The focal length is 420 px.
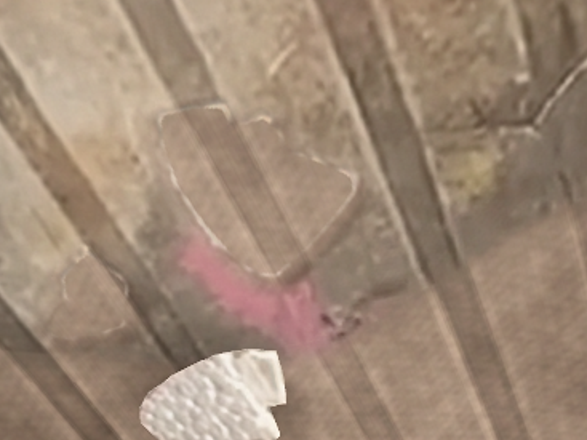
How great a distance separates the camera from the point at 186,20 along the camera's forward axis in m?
0.106

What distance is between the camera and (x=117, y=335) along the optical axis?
133 mm

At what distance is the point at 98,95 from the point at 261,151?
45 mm

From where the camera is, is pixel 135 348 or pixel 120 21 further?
pixel 135 348

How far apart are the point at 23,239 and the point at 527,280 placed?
0.153 meters

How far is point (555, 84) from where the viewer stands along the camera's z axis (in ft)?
0.358

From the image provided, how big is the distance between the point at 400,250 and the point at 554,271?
0.048 m

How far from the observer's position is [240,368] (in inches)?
4.61

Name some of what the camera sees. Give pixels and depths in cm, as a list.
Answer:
- larger white scrap (221, 436): 12.5 cm

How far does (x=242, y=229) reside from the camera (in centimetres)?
12.3

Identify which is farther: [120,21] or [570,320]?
[570,320]

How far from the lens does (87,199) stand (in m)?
0.120

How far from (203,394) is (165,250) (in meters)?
0.045

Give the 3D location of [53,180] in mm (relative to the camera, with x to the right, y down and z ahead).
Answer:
(-67, -11, 118)

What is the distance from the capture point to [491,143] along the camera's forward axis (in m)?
0.115

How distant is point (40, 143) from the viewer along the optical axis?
0.376 ft

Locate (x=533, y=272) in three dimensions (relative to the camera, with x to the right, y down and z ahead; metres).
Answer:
(0.074, 0.017, 0.128)
